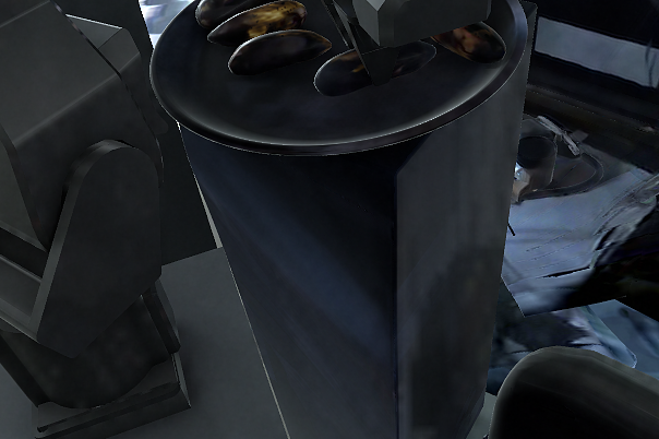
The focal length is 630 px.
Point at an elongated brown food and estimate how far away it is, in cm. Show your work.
Pixel: (284, 50)
Endpoints: (228, 63), (323, 37)
Span in pixels = sqrt((323 - 228)**2 + (63 - 37)**2) = 98 px
Actual span ~ 7.9 cm
Distance from the camera = focal length * actual span / span in pixels = 630 * 7.9 / 98 = 50.8 cm
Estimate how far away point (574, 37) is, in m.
1.550
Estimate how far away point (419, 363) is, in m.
0.645
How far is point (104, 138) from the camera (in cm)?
21.1
